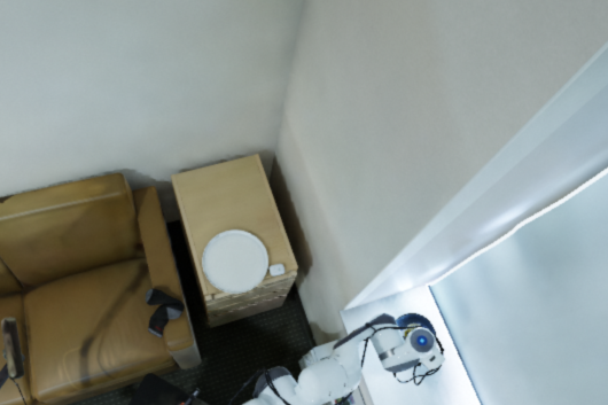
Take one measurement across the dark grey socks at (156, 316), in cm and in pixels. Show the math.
Actual size ~ 16.7 cm
Opposite edges: (149, 331), (168, 294)
Apparent size = sqrt((168 - 149)**2 + (331 - 294)**2) = 42 px
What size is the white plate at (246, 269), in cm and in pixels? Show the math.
Actual size ~ 26.2 cm
Opposite edges: (212, 284), (258, 238)
Apparent size = sqrt((258 - 212)**2 + (284 - 238)**2) = 65 px
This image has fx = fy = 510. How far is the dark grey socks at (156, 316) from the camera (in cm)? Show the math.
Depth = focal length * actual size / apparent size = 510 * 16.7 / 42 = 202.8 cm
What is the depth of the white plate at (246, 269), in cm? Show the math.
Depth = focal length * actual size / apparent size = 510 * 26.2 / 65 = 205.6 cm
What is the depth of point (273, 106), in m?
2.01
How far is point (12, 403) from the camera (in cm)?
204.5
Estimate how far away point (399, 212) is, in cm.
126.5
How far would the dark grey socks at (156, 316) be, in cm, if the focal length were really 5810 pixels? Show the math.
Depth = focal length * actual size / apparent size = 5810 * 16.7 / 42 = 2310.2 cm
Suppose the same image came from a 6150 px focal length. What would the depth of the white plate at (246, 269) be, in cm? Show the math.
Depth = focal length * actual size / apparent size = 6150 * 26.2 / 65 = 2478.9 cm
